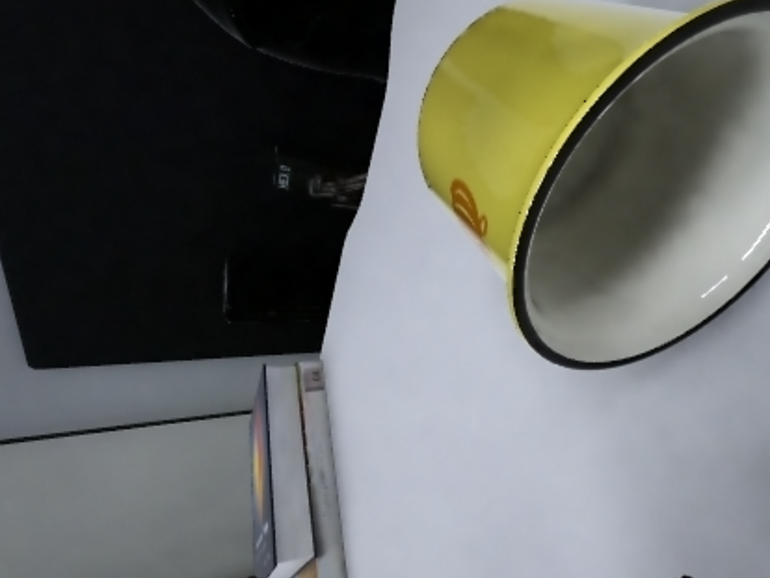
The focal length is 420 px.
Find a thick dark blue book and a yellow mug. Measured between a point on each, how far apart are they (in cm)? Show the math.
Thick dark blue book: at (285, 486), depth ≈ 49.1 cm
Yellow mug: at (674, 173), depth ≈ 15.0 cm
Difference across the image ≈ 39.9 cm
Depth difference = 49.1 - 15.0 = 34.1 cm
Straight-line distance = sqrt(difference across the image^2 + depth difference^2) = sqrt(39.9^2 + 34.1^2) = 52.5 cm
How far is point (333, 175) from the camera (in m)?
0.795
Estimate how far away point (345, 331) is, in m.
0.508
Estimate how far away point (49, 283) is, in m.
0.731
